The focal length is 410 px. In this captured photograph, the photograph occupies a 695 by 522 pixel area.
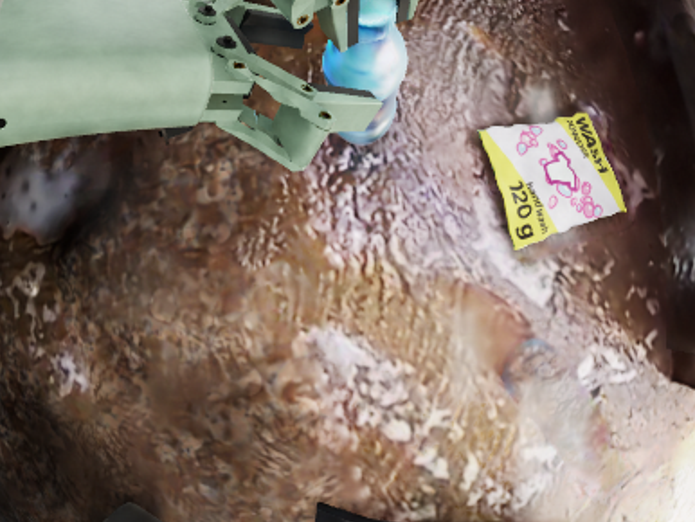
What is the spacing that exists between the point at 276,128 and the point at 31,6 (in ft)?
0.440

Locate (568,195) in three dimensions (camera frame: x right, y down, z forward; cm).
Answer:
(19.8, -5.9, 33.3)

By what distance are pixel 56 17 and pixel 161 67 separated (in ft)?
0.184

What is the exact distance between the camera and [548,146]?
33.5cm

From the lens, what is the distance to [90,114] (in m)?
0.132

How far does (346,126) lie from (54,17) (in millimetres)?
159

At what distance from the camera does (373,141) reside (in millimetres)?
349

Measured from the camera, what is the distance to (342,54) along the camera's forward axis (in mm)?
229

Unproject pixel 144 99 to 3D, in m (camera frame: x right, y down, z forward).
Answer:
(-0.079, -0.065, 0.142)

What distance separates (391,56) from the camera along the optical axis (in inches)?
9.11

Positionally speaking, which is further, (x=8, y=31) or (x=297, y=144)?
(x=297, y=144)

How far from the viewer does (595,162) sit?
13.36 inches

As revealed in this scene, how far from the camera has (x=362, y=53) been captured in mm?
222

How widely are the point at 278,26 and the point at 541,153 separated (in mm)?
244

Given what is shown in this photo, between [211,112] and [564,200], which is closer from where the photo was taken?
[211,112]

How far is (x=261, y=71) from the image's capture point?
0.175 m

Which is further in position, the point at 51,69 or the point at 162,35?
the point at 162,35
